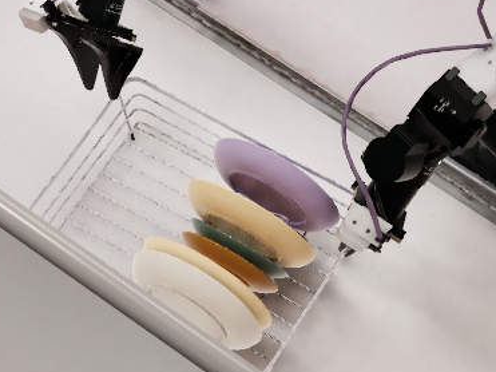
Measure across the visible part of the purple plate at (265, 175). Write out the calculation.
True size ≈ 19.4 cm
Edges: (214, 146), (336, 223)
Size in pixels = √((336 − 214)² + (223 − 146)²) = 144 px
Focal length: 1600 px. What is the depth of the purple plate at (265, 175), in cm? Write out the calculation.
Depth = focal length × true size / size in pixels = 1600 × 19.4 / 144 = 215.6 cm
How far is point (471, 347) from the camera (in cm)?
218.6
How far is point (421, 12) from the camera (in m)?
2.42
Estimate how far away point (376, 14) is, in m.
2.42
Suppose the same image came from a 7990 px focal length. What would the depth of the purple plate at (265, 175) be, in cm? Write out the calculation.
Depth = focal length × true size / size in pixels = 7990 × 19.4 / 144 = 1076.4 cm
